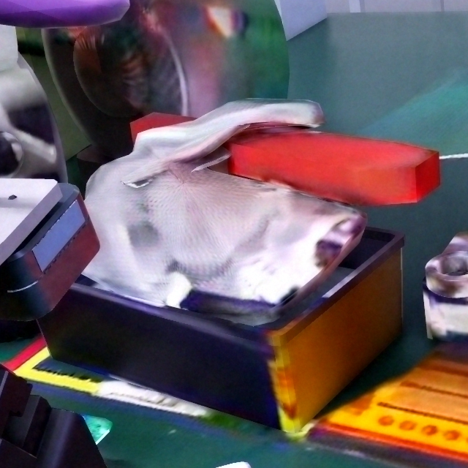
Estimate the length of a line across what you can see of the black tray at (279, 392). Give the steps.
Physical size ≈ 21.4 cm
Edges: (88, 370), (402, 317)
Size in the image = √((402 - 88)² + (370 - 317)²) = 318 px
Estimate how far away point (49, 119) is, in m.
0.71
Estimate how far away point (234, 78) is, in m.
0.82
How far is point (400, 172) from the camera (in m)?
0.59
